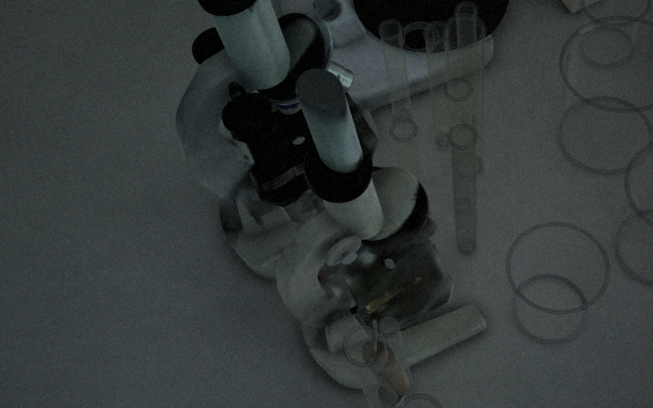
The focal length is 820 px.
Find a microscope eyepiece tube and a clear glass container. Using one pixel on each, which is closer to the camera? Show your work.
Microscope eyepiece tube: at (324, 129), depth ~ 39.3 cm
Clear glass container: at (549, 299), depth ~ 60.9 cm
Compare the depths: 39.3 < 60.9
Closer: microscope eyepiece tube
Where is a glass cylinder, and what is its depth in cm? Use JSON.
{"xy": [407, 126], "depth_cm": 54.2}
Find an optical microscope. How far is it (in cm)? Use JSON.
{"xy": [357, 240], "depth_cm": 47.2}
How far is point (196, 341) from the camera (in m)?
0.64
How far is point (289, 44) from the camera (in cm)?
52.3
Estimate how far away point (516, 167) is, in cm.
66.9
